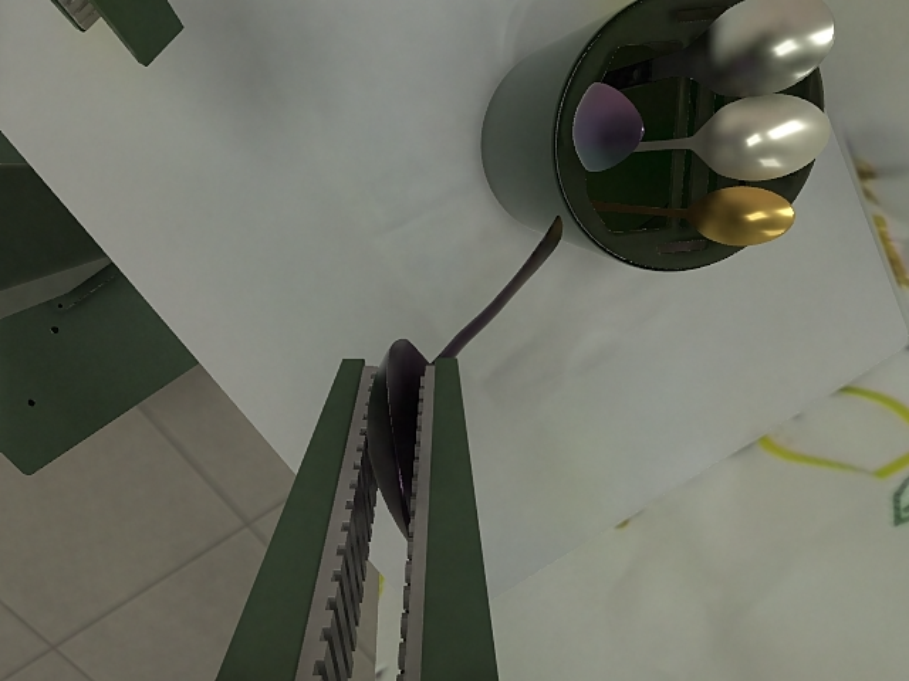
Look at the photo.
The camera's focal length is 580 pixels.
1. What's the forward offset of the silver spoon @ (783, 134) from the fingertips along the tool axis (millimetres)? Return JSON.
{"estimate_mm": 170}
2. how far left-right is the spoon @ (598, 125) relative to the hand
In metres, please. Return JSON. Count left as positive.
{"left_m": -0.075}
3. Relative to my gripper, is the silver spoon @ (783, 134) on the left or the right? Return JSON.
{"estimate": "right"}
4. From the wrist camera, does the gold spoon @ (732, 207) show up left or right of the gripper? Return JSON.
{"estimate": "right"}
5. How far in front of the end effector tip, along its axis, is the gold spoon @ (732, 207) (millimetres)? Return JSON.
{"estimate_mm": 166}
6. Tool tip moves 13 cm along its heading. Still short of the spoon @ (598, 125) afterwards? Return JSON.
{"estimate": true}
